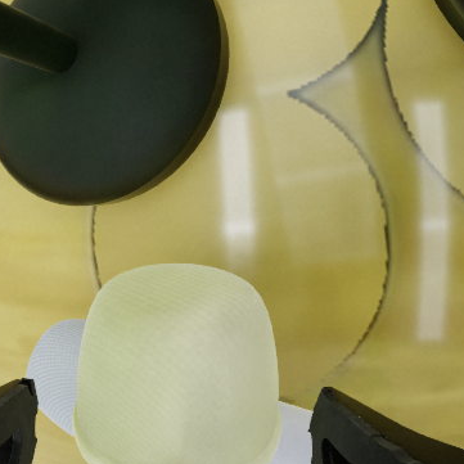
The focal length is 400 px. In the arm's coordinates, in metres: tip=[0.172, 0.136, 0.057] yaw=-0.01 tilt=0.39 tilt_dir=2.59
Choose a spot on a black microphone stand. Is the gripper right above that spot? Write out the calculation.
Black microphone stand: pixel (59, 103)
Spot straight below the gripper: (202, 369)
Gap right in the image ≈ -0.062 m
Gap up in the image ≈ 0.084 m
Image right, in the arm's axes = (cos(yaw), sin(yaw)) = (cos(-0.01), sin(-0.01)) = (1.000, -0.010)
Image up, in the arm's axes = (-sin(yaw), cos(yaw)) = (0.010, 1.000)
Move = gap right · image right + gap up · image up = -0.062 · (1.000, -0.010) + 0.084 · (0.010, 1.000) = (-0.061, 0.085) m
New position = tip + move = (0.172, 0.136) + (-0.061, 0.085) = (0.111, 0.221) m
Length of the move = √((-0.061)² + 0.085²) = 0.105 m
Lined up (within 0.02 m)? 0.105 ≥ 0.02, so no
